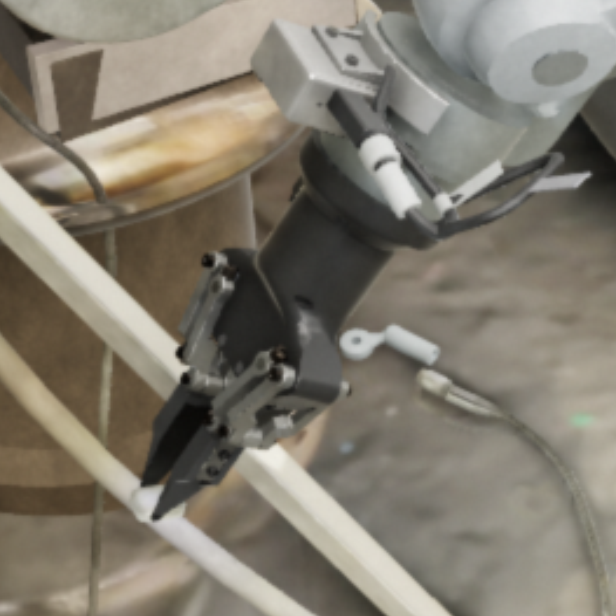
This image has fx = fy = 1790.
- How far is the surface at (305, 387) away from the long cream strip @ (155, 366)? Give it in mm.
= 186
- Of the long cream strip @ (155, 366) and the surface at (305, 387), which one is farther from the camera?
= long cream strip @ (155, 366)
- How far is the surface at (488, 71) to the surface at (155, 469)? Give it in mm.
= 261
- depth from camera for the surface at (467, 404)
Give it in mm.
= 1167
